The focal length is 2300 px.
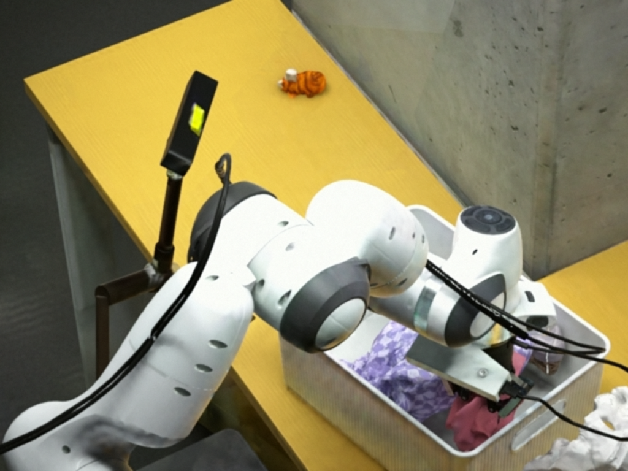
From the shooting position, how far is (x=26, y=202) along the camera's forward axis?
4.59m

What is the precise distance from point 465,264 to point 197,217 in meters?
0.43

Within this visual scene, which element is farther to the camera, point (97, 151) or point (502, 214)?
point (97, 151)

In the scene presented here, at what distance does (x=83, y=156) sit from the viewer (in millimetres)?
3588

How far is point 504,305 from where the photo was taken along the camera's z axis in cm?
282.0

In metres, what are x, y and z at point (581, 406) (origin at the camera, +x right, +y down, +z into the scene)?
(0.361, 0.231, 3.111)

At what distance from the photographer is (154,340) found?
2391 millimetres

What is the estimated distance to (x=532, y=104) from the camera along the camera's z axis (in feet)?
10.44

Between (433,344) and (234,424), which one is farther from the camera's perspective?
(234,424)

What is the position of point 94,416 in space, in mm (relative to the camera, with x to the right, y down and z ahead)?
(-232, 191, 2434)

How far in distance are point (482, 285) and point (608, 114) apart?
542 millimetres

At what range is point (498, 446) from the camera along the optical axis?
2.99 metres

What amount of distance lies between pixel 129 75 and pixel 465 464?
1056 millimetres

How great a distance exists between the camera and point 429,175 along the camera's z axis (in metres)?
3.54

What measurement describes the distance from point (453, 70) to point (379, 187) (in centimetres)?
25.3

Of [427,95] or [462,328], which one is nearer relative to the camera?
[462,328]

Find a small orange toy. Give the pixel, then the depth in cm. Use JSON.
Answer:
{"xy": [295, 85], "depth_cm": 366.5}

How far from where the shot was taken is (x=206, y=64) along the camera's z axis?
12.250 ft
